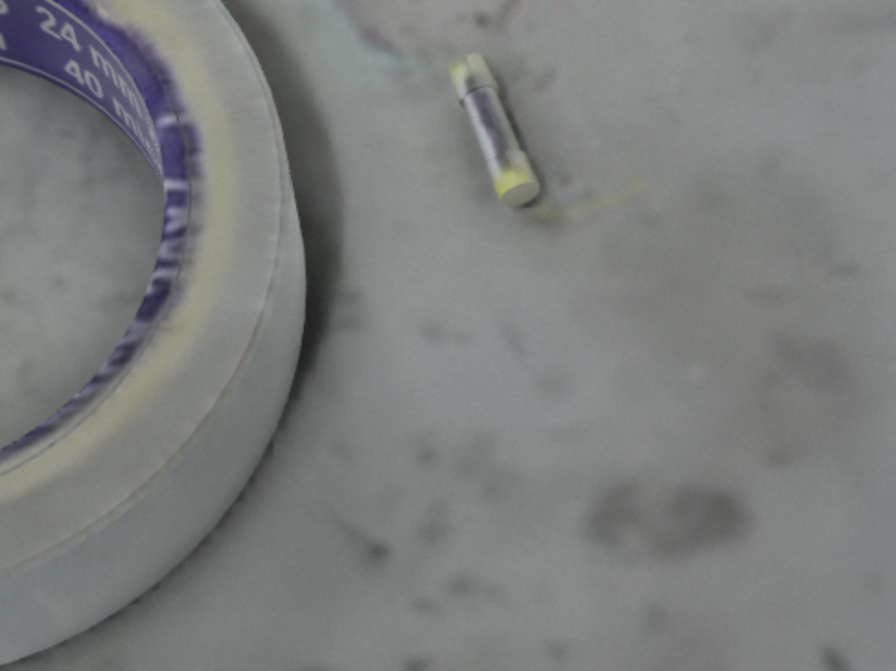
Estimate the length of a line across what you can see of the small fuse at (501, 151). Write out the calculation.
True span ≈ 2.1 cm
Endpoints: (463, 57), (523, 203)
Span in the image = √((523 - 463)² + (203 - 57)²) = 158 px
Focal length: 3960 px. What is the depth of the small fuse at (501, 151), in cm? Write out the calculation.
Distance = focal length · true span / span in the image = 3960 · 2.1 / 158 = 52.6 cm
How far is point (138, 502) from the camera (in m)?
0.461
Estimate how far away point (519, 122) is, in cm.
51.0
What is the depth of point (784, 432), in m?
0.486
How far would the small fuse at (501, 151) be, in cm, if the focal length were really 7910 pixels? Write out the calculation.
Distance = focal length · true span / span in the image = 7910 · 2.1 / 158 = 105.1 cm
